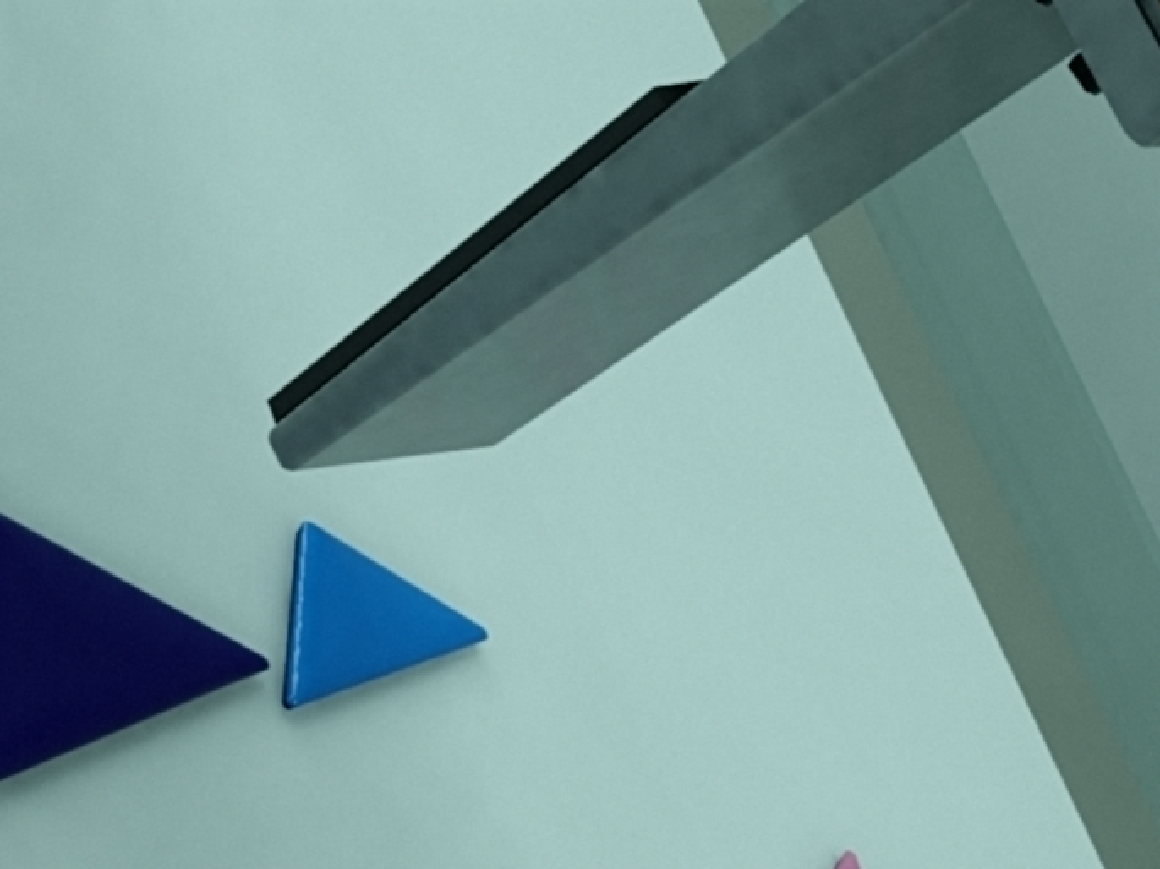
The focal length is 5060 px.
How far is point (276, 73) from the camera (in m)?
0.639
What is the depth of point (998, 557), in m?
2.193
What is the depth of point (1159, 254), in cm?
217.7
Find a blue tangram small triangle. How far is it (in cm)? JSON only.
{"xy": [359, 607], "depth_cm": 59.2}
